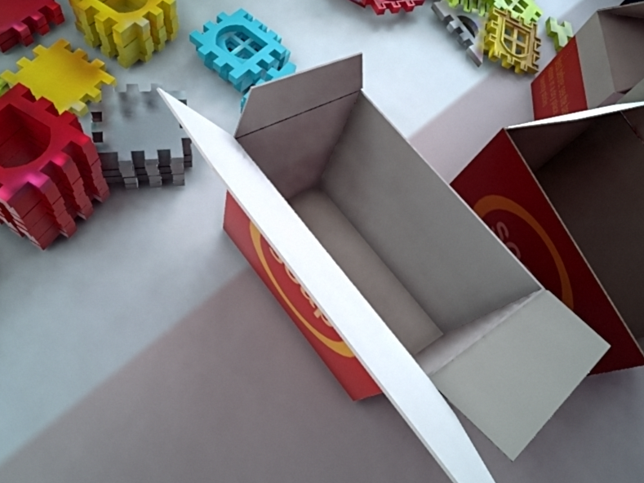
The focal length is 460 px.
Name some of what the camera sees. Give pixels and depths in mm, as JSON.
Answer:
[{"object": "red carton", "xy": [319, 212], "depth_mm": 284}]

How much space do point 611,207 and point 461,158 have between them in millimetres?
97

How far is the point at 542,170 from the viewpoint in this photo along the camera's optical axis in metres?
0.320

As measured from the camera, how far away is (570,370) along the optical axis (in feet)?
0.531

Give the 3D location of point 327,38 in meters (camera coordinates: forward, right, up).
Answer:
(0.348, 0.004, 0.156)

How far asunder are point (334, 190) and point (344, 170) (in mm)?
23

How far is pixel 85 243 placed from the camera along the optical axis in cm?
24.2

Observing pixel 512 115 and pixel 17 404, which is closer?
pixel 17 404

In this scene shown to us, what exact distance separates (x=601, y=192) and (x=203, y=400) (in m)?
0.260

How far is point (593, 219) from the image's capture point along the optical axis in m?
0.295

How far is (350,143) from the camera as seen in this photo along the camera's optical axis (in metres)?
0.242

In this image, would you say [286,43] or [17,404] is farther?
[286,43]

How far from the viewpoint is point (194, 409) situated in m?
0.224

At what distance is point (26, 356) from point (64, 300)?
31 mm

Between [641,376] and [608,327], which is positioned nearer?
[608,327]

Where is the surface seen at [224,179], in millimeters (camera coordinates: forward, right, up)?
(116, -25, 16)

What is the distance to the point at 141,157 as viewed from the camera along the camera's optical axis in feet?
0.803

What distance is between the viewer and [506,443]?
0.473 ft
